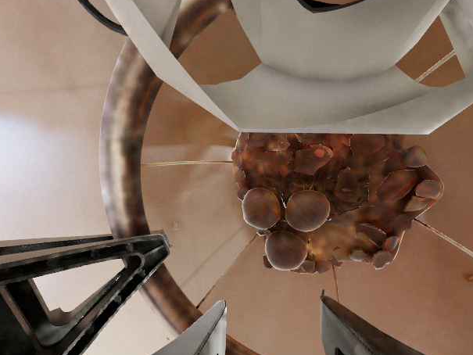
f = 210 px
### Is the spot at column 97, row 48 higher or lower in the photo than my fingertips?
higher

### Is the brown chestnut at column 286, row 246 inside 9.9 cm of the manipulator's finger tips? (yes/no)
yes

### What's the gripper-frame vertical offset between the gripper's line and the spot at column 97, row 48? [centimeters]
16.6 cm up

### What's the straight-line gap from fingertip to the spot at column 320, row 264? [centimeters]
6.6 cm

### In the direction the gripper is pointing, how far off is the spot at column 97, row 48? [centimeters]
12.2 cm

